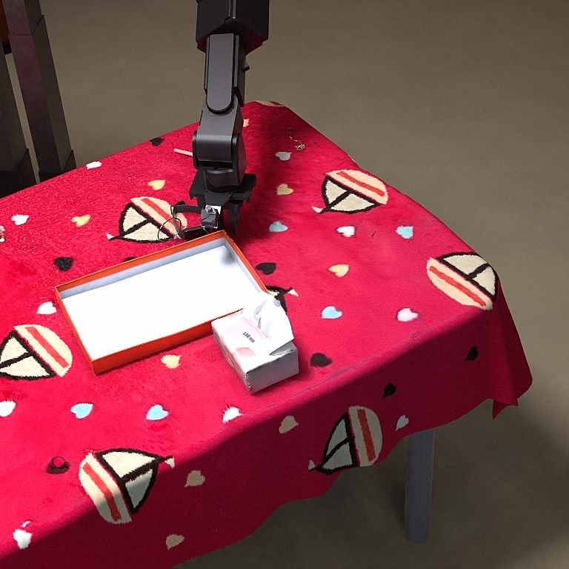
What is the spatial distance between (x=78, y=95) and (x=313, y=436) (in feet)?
7.05

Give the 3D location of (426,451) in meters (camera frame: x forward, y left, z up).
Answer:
(2.147, -0.260, -0.307)

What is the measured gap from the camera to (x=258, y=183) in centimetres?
211.0

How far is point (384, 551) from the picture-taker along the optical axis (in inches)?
91.44

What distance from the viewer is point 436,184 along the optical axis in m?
3.21

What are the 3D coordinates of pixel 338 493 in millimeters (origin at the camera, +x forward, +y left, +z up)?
(2435, -113, -436)

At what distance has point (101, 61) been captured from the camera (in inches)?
148.63

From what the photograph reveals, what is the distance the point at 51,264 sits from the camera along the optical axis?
6.454 feet

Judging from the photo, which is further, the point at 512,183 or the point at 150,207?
the point at 512,183

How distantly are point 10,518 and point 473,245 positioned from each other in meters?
1.72

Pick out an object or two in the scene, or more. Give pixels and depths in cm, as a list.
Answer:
- tissue pack (251, 327): 173.5 cm
- orange cardboard tray (172, 286): 190.5 cm

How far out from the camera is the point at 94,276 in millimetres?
1896

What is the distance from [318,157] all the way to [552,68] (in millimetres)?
1701

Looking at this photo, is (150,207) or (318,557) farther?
(318,557)

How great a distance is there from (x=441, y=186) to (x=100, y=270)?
151.4 cm

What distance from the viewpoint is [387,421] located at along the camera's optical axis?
185.0 centimetres

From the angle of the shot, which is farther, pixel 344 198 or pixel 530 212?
pixel 530 212

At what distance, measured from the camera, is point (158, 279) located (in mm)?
1918
